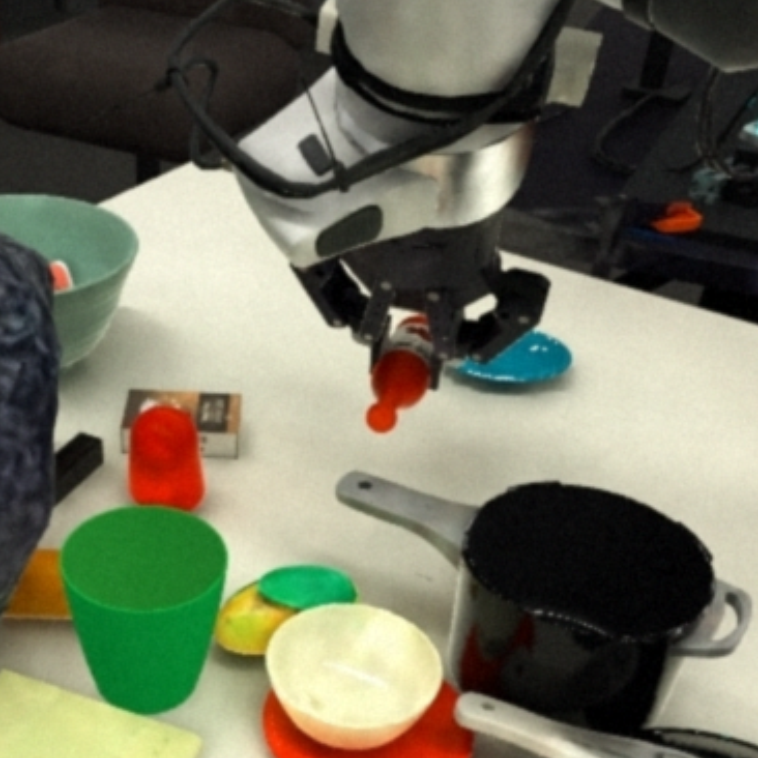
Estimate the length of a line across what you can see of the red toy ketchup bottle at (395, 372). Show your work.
True size ≈ 3.3 cm
Edges: (377, 363), (428, 388)
Size in the image = √((428 - 377)² + (388 - 363)²) = 57 px
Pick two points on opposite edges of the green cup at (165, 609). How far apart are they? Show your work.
True size ≈ 6.7 cm
Edges: (70, 609), (219, 609)
Size in the image = 219 - 70 = 149 px
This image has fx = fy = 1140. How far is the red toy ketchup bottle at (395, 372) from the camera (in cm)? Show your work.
Distance from the camera = focal length × true size / size in the image = 1140 × 3.3 / 57 = 66.0 cm
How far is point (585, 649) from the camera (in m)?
0.49
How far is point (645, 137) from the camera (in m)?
1.24
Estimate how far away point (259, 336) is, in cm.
85.7
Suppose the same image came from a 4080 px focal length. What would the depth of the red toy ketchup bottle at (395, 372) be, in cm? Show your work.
Distance from the camera = focal length × true size / size in the image = 4080 × 3.3 / 57 = 236.2 cm
